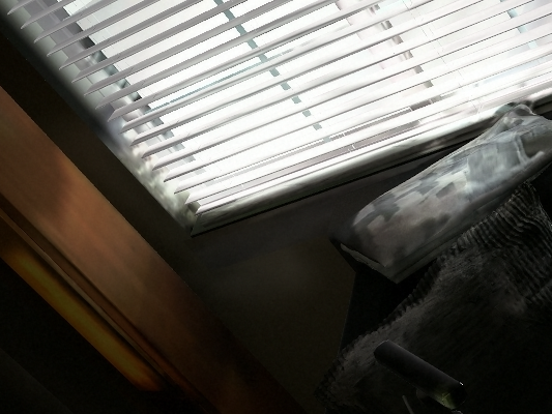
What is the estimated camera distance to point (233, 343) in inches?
115.68

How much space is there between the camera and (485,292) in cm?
209.8

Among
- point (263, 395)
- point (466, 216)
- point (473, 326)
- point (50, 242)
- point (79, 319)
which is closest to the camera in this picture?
point (473, 326)

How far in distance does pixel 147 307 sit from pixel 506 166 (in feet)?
2.949

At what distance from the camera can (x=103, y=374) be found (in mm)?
2816

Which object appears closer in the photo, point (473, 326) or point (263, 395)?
point (473, 326)

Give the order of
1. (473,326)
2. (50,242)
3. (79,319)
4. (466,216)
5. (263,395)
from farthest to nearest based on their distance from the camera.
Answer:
1. (263,395)
2. (79,319)
3. (50,242)
4. (466,216)
5. (473,326)

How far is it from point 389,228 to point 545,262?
0.337 m

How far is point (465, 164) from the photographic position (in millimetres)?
2314

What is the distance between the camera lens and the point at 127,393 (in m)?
2.844

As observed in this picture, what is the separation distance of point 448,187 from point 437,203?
0.131ft

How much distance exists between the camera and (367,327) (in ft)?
7.974

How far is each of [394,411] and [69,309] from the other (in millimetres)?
792

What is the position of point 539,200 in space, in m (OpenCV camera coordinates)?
(0.481, -0.012, 2.108)

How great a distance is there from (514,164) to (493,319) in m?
0.312

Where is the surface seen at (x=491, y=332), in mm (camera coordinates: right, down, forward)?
(390, 228, 2086)

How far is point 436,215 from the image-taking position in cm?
225.1

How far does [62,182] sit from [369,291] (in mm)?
718

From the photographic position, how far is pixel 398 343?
7.055ft

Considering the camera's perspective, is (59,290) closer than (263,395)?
Yes

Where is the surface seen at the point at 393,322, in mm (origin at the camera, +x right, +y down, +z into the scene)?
(220, 217, 2171)

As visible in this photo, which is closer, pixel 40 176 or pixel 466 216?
pixel 466 216

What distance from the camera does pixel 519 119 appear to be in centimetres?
230.5
